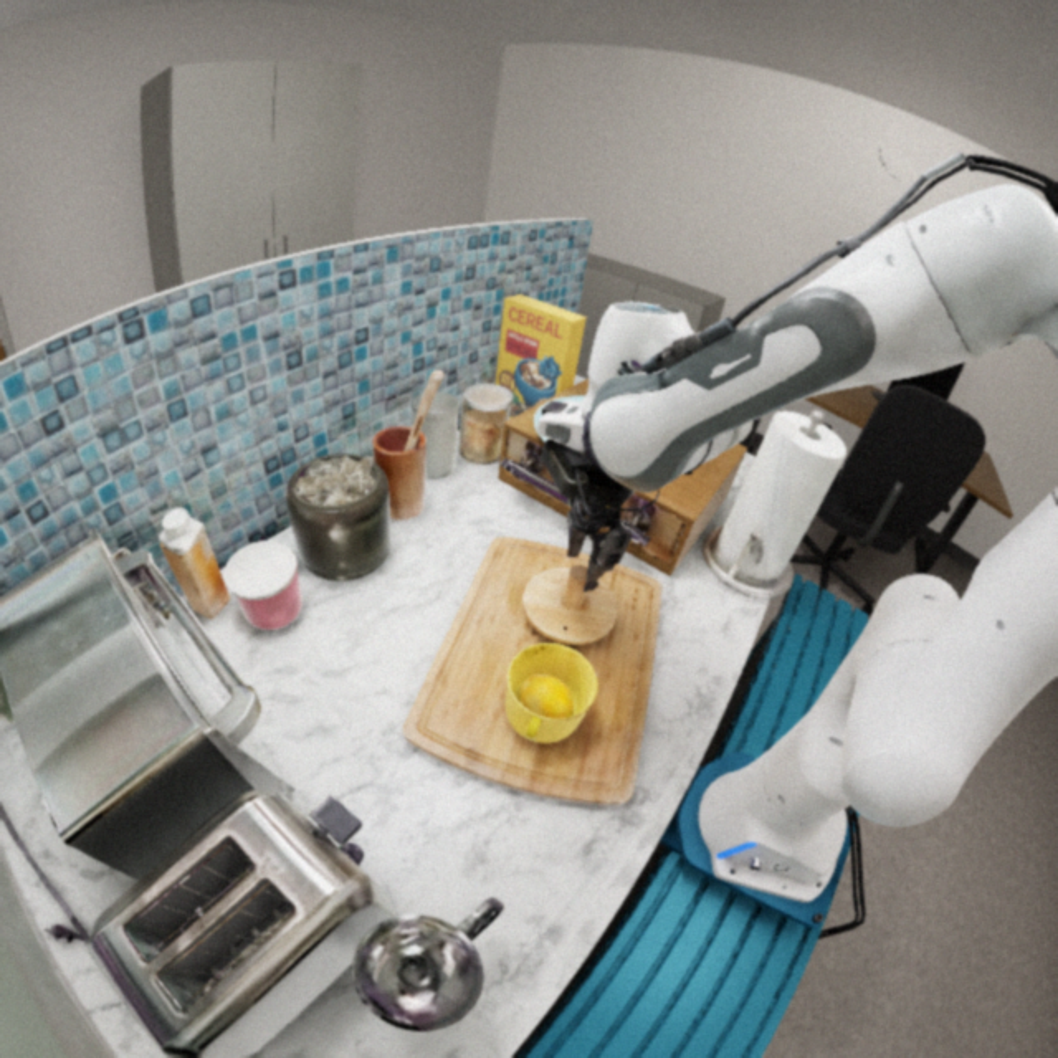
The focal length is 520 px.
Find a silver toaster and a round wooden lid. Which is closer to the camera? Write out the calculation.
Silver toaster: at (215, 941), depth ≈ 27.6 cm
Round wooden lid: at (571, 622), depth ≈ 73.7 cm
Depths: 27.6 < 73.7
Closer to the camera: silver toaster
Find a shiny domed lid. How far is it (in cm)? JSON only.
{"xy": [425, 989], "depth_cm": 26.5}
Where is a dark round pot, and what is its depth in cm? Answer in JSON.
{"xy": [338, 533], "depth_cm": 72.0}
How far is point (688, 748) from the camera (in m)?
0.647
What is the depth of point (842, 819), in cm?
48.9
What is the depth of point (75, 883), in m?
0.350
